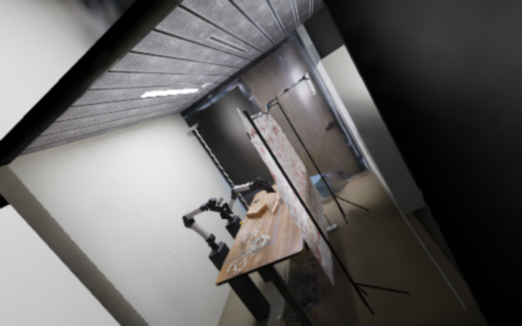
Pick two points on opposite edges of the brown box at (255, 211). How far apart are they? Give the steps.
Physical size ≈ 22.3 cm
Opposite edges: (249, 219), (264, 203)
Apparent size = √((264 − 249)² + (219 − 203)²) = 22 px
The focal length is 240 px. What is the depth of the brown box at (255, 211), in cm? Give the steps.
Distance from the camera = focal length × physical size ÷ apparent size = 240 × 22.3 ÷ 22 = 243.3 cm
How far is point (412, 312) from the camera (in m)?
1.703
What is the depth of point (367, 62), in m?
1.078
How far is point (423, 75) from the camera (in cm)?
105.7
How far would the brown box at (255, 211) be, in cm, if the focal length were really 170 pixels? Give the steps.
Distance from the camera = focal length × physical size ÷ apparent size = 170 × 22.3 ÷ 22 = 172.3 cm
